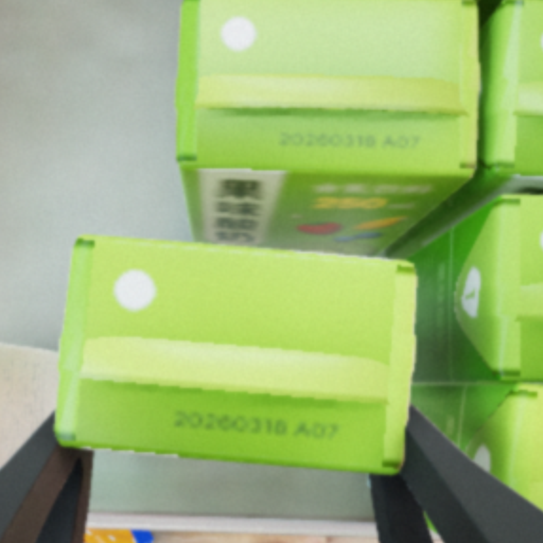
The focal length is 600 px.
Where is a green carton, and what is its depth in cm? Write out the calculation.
Position in the image: (233, 360)
Edge pixels: (58, 339), (414, 369)
Apparent size = √((414 - 58)² + (369 - 339)²) = 357 px
True size ≈ 6.4 cm
Depth = focal length · true size / apparent size = 600 · 6.4 / 357 = 10.8 cm
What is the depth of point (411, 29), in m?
0.128
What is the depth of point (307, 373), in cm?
10.7
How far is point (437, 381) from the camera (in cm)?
15.7
